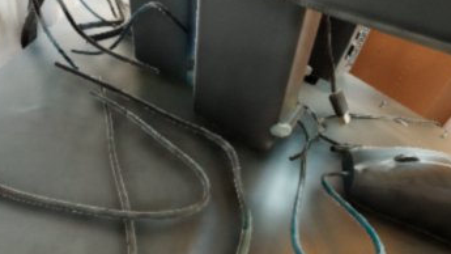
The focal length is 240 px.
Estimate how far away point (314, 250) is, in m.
0.113
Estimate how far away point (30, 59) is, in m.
0.181
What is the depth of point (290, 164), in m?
0.168
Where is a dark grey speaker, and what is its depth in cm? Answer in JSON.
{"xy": [256, 33], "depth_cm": 13.4}
